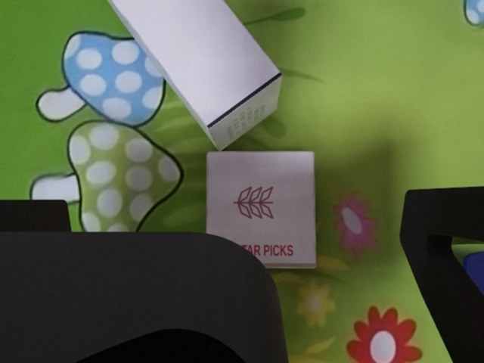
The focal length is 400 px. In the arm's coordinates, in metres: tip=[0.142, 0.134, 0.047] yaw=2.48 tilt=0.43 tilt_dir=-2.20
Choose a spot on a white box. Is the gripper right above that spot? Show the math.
White box: pixel (278, 211)
Where the gripper would land: (238, 220)
Gap right in the image ≈ 0.014 m
Gap up in the image ≈ 0.003 m
Image right, in the arm's axes = (cos(yaw), sin(yaw)) = (cos(2.48), sin(2.48)) = (-0.789, 0.614)
Image up, in the arm's axes = (-sin(yaw), cos(yaw)) = (-0.614, -0.789)
Move = gap right · image right + gap up · image up = 0.014 · (-0.789, 0.614) + 0.003 · (-0.614, -0.789) = (-0.013, 0.006) m
New position = tip + move = (0.142, 0.134) + (-0.013, 0.006) = (0.129, 0.140) m
Distance to move = √((-0.013)² + 0.006²) = 0.014 m
Lined up (within 0.02 m)? 0.014 < 0.02, so yes
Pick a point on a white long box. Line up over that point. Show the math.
White long box: pixel (249, 91)
Where the gripper would land: (238, 220)
Gap right in the image ≈ 0.004 m
Gap up in the image ≈ 0.046 m
Image right, in the arm's axes = (cos(yaw), sin(yaw)) = (cos(2.48), sin(2.48)) = (-0.789, 0.614)
Image up, in the arm's axes = (-sin(yaw), cos(yaw)) = (-0.614, -0.789)
Move = gap right · image right + gap up · image up = 0.004 · (-0.789, 0.614) + 0.046 · (-0.614, -0.789) = (-0.031, -0.034) m
New position = tip + move = (0.142, 0.134) + (-0.031, -0.034) = (0.111, 0.100) m
Distance to move = √((-0.031)² + (-0.034)²) = 0.046 m
Already lined up (within 0.02 m)? 0.046 ≥ 0.02, so no
